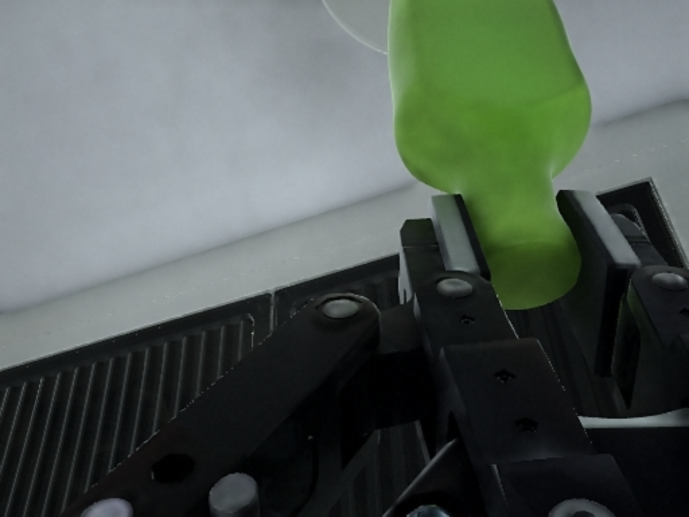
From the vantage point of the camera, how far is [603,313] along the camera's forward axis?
137 mm

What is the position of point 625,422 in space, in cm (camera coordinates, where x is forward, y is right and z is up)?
(9.7, 3.4, -2.0)

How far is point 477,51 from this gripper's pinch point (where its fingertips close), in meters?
0.042

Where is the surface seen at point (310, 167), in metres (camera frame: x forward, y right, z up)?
(0.425, -0.018, 0.048)

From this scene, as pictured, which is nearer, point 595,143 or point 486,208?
point 486,208

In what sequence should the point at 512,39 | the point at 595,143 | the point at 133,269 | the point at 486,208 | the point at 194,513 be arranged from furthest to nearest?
the point at 133,269
the point at 595,143
the point at 512,39
the point at 486,208
the point at 194,513

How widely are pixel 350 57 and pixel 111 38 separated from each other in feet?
0.362

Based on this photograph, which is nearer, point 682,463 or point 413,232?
point 682,463

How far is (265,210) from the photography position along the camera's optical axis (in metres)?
0.446

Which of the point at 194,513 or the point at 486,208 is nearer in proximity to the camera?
the point at 194,513

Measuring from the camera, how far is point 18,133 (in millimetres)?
404

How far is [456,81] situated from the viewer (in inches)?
6.59

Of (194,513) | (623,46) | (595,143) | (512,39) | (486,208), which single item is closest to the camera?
(194,513)

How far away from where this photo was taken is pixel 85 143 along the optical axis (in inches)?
16.11

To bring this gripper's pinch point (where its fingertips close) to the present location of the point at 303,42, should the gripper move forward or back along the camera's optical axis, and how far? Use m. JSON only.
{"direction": "forward", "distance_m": 0.201}

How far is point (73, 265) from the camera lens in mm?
474

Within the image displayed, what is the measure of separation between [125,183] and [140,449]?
355 mm

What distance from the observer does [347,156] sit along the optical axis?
0.420 m

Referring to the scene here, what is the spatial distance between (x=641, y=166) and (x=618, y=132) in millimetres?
28

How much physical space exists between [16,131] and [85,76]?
0.052 m

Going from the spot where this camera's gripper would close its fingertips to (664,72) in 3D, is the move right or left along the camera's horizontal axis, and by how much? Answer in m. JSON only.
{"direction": "right", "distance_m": 0.121}

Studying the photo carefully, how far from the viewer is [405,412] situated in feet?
0.407

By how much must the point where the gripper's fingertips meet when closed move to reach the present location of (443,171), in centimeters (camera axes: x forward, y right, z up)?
(0.2, -1.2, 1.5)

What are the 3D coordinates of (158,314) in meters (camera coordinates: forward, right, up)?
(0.446, -0.104, -0.031)

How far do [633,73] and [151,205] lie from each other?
0.259 metres

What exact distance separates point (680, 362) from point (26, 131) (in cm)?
37.0

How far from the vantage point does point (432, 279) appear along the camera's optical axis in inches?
4.98
